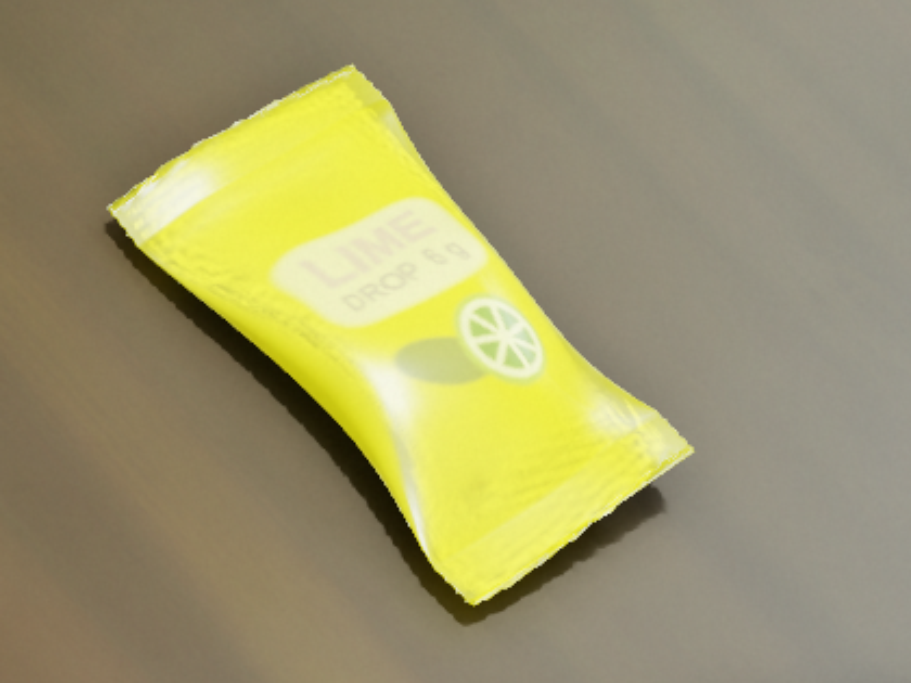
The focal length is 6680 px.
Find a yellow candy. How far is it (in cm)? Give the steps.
Pixel: (356, 276)
Edges: (224, 130), (580, 535)
Size in pixels = sqrt((580 - 224)^2 + (535 - 130)^2) = 539 px
Physical size: about 6.0 cm
Depth = focal length * physical size / size in pixels = 6680 * 6.0 / 539 = 74.4 cm
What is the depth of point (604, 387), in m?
0.723
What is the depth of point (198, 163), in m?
0.721
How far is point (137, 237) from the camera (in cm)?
71.5
